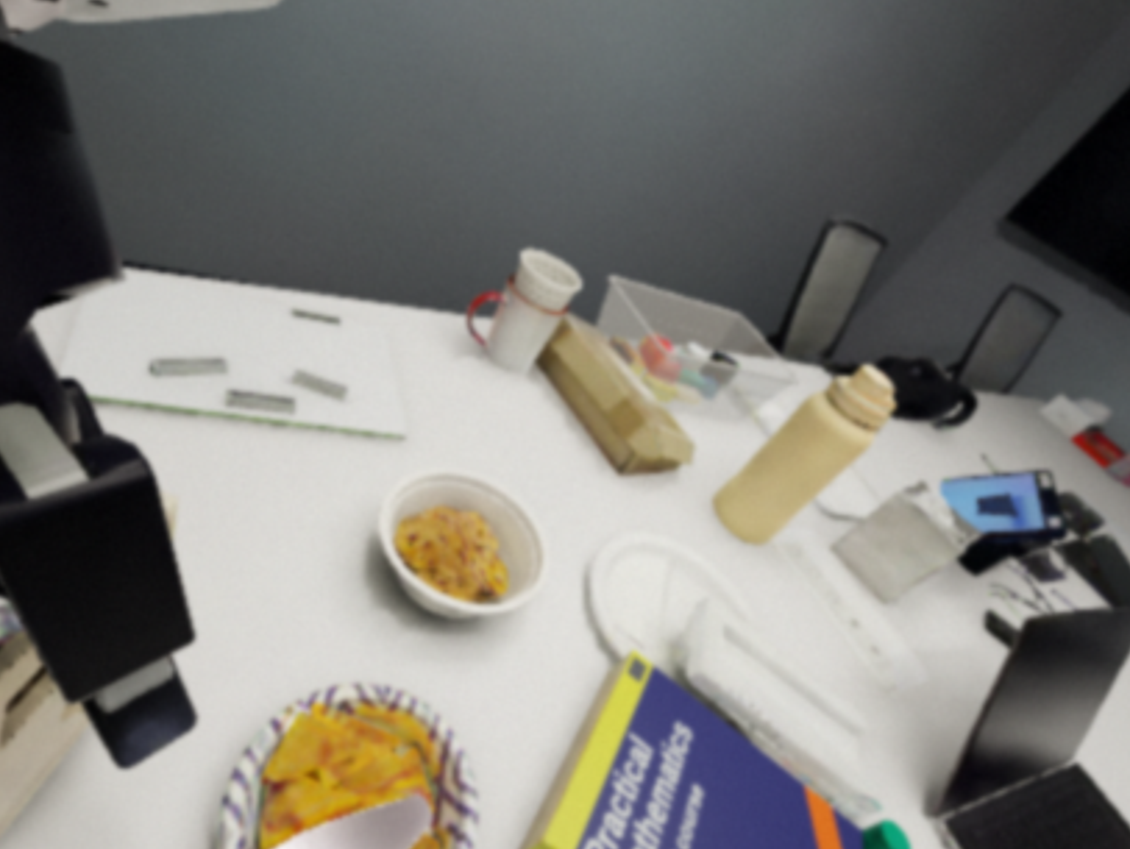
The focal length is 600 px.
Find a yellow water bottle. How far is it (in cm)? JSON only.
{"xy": [747, 499], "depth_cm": 77.9}
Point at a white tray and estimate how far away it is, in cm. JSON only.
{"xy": [797, 705], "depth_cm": 58.9}
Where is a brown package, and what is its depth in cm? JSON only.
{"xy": [594, 391], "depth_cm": 78.0}
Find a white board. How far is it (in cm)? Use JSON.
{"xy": [232, 327], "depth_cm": 63.7}
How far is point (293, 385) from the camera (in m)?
0.617
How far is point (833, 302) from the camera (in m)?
1.803
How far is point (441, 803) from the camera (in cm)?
39.6
